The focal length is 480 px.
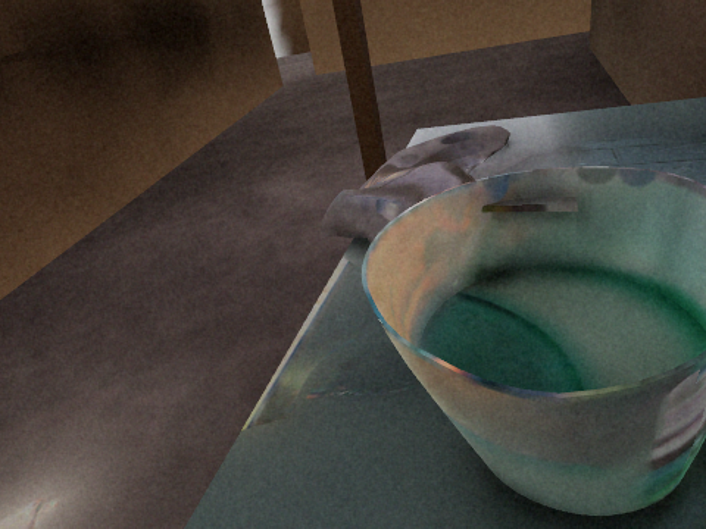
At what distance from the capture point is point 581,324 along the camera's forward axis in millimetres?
167

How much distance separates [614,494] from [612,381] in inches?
1.25

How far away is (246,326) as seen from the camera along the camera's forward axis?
1.617m

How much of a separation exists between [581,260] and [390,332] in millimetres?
109

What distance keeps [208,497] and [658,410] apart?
164 millimetres

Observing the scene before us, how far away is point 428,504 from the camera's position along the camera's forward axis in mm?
172

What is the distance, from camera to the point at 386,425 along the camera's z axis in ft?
0.676

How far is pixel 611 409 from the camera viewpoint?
9.8 cm

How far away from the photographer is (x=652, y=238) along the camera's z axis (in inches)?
6.56

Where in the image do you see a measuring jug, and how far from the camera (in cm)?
[605, 268], 18.6 cm

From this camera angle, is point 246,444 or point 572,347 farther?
point 246,444

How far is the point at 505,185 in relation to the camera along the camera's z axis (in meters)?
0.187

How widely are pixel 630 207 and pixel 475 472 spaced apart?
0.111 metres

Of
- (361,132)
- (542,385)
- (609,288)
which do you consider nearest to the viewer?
(542,385)

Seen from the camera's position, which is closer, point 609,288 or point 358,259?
point 609,288

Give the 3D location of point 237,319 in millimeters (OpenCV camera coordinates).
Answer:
(-399, 191, 1666)

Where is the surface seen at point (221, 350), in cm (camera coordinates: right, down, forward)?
(-41.7, 27.3, 153.0)

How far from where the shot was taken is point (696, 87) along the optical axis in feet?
5.809
